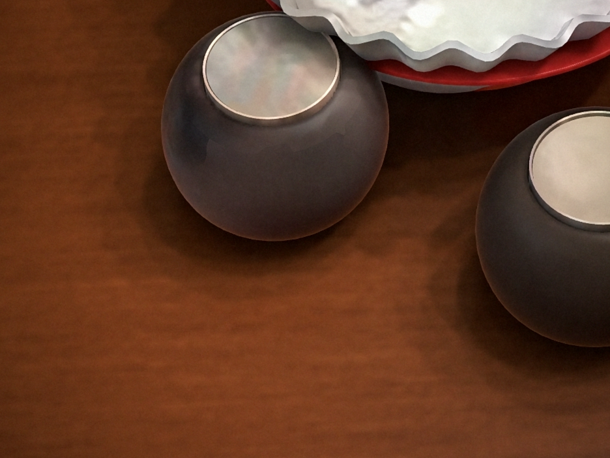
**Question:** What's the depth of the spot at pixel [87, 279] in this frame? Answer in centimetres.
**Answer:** 70.0

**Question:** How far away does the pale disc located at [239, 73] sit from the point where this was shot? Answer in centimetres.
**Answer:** 67.4

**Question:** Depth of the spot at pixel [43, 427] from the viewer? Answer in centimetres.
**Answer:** 67.0

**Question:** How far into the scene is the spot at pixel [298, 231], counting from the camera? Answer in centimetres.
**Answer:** 68.5

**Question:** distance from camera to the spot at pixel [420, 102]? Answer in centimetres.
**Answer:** 73.5

